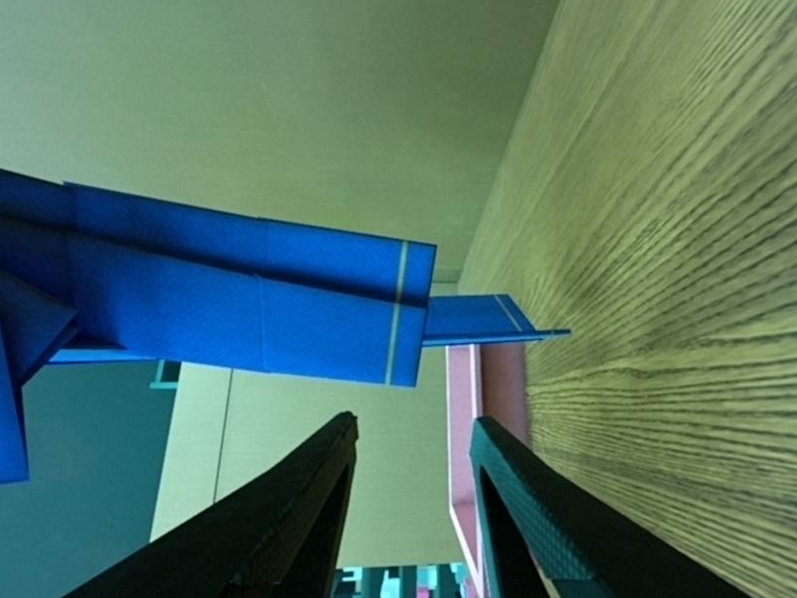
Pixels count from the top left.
how much left or right till im lined up with pixel 397,42
Measure in centimetres. Use signs: + is right.
Answer:
-1.7
How far is pixel 397,42 beyond where the jaws currently end, along the gripper axis in centimetres?
Answer:
38.3
Looking at the wrist camera feed, what's the up/down separation between pixel 397,42 and the gripper's pointing line in centimetres? Positive means down.
Answer:
-21.3
